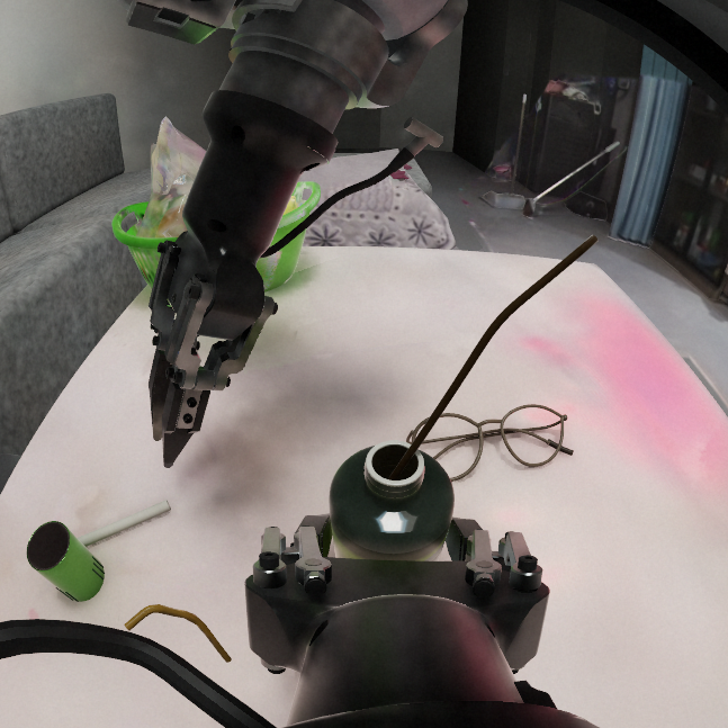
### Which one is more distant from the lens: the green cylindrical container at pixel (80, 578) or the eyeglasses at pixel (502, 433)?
the eyeglasses

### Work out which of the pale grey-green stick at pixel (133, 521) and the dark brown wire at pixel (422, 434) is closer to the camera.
the dark brown wire

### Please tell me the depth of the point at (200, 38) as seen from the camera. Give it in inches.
approx. 5.4 inches

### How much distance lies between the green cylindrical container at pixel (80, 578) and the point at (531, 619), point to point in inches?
approx. 9.6 inches

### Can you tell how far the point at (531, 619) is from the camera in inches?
approx. 3.7 inches

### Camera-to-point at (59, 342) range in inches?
approx. 32.4 inches

